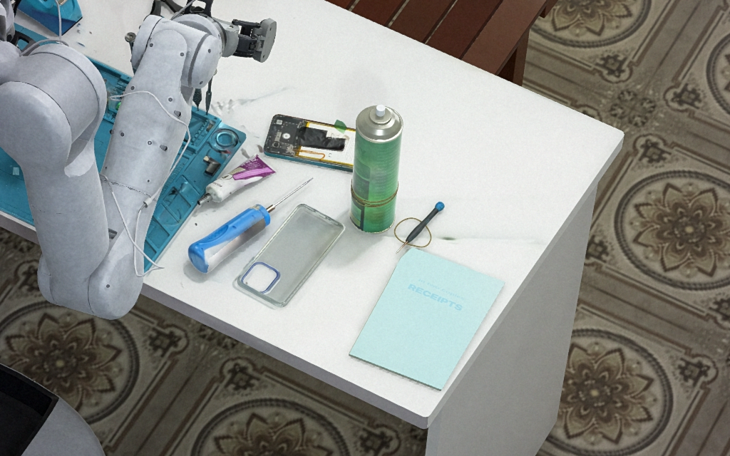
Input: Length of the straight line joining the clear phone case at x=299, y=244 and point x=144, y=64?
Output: 1.4 feet
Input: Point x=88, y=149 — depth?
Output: 12.0 feet
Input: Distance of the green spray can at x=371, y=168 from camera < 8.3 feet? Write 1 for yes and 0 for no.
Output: 0
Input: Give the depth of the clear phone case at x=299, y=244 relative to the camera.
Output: 13.5 feet
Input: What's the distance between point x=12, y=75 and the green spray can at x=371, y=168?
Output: 2.1 feet
